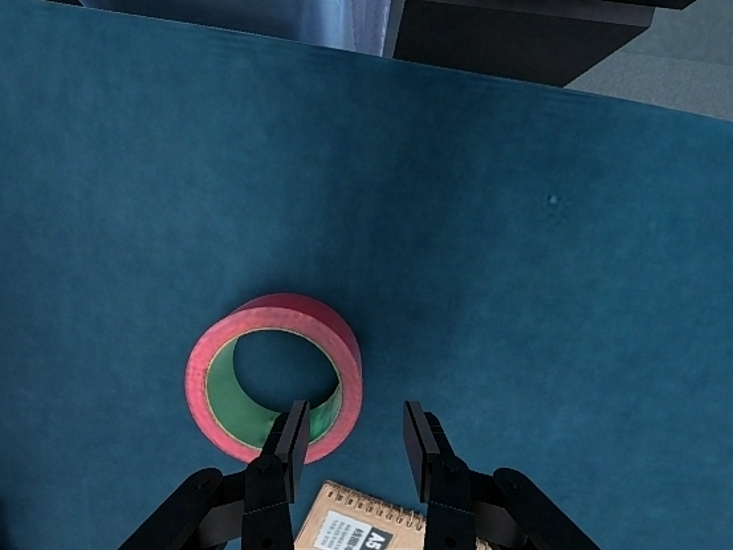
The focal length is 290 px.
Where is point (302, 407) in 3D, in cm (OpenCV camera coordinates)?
(-3.0, 6.2, 12.9)

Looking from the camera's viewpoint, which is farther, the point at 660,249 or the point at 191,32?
the point at 660,249

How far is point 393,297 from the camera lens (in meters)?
0.19

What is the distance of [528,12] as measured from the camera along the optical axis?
17.5cm

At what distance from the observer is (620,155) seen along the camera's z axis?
18.7 centimetres

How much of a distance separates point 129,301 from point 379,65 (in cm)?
21.8

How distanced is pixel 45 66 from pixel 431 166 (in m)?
0.23

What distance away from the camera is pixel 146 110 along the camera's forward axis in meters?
0.17

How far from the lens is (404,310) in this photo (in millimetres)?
195

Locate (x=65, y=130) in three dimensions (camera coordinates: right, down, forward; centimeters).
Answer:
(-18.2, -8.6, 17.0)

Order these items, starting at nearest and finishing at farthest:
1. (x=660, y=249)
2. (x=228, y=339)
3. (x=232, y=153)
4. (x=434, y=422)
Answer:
1. (x=434, y=422)
2. (x=228, y=339)
3. (x=232, y=153)
4. (x=660, y=249)

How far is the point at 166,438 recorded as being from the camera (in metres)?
0.20

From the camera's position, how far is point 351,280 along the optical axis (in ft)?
0.62

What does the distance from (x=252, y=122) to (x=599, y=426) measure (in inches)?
12.53

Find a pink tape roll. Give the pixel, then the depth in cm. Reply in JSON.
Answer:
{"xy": [216, 418], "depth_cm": 16.2}

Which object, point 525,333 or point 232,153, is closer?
point 232,153

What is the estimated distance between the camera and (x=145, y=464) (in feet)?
0.67

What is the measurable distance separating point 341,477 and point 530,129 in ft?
0.90
